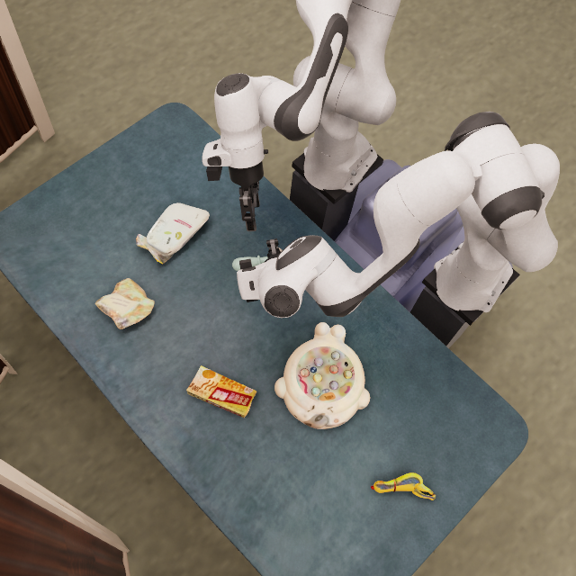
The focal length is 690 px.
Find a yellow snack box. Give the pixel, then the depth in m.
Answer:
(231, 394), 1.669 m

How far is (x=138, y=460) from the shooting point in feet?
7.61

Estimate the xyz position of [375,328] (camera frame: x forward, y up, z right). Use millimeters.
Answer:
(1795, -106, 227)

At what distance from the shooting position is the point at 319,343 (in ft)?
5.63

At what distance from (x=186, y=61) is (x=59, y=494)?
1877 millimetres

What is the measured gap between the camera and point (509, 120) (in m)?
3.04

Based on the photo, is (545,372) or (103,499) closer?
(103,499)

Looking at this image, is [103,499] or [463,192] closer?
[463,192]

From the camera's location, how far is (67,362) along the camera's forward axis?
8.025 ft

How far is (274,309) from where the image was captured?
1.35 m

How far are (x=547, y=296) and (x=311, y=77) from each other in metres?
1.69

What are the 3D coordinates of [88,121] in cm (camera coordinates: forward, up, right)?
(289.2, 69.6, -83.1)

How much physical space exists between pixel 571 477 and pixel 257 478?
1.32 m

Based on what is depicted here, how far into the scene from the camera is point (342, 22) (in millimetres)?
1374

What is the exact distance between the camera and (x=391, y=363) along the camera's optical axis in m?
1.76

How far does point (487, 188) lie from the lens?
1.20 m

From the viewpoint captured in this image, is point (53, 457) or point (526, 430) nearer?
point (526, 430)

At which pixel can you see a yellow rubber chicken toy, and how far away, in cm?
(396,485), 160.3 cm

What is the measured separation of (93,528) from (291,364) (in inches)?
24.13
